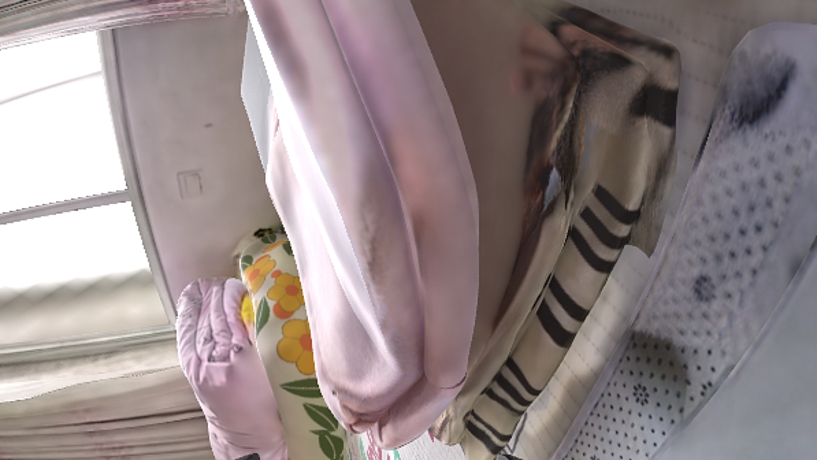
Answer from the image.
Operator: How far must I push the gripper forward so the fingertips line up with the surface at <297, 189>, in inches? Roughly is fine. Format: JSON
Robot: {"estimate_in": 7}
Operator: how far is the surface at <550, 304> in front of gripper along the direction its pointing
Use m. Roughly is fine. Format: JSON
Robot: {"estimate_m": 0.05}
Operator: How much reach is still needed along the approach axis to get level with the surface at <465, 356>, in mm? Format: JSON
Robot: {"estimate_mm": 24}
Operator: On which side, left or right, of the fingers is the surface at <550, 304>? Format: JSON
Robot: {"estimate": "right"}
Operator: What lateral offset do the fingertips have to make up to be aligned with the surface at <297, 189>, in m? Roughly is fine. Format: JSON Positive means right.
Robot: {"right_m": -0.06}
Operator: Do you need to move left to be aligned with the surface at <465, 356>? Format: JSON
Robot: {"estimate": false}
